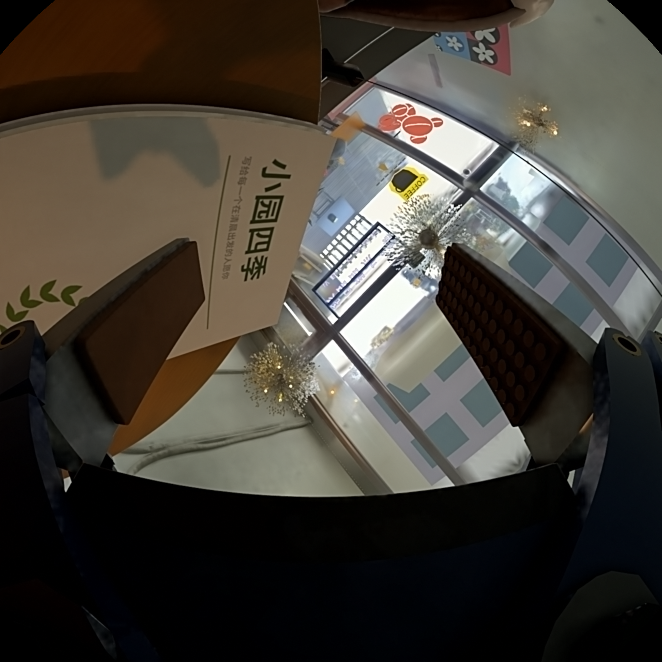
Query: Which is closest to the pincers, point (246, 317) or point (125, 268)?
Result: point (125, 268)
Query: Distance from the end of the fingers to the white book at (166, 107), please. In inches, please. Number only.
Result: 4.3
Query: What forward distance along the approach axis separates the fingertips from point (244, 117) in inches? Number only.
Result: 2.6
